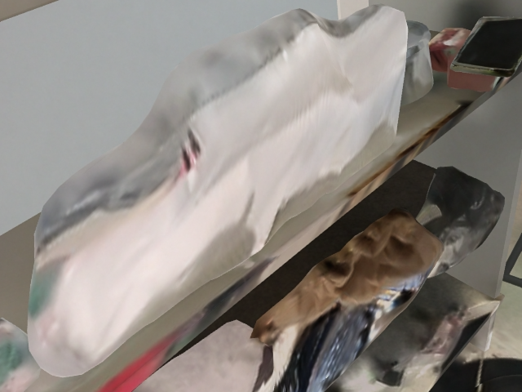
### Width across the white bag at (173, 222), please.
About 16.4 cm across.

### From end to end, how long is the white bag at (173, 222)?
About 46.0 cm.

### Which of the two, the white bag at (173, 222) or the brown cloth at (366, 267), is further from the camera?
The brown cloth is the farther one.

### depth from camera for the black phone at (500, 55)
About 60.6 cm.

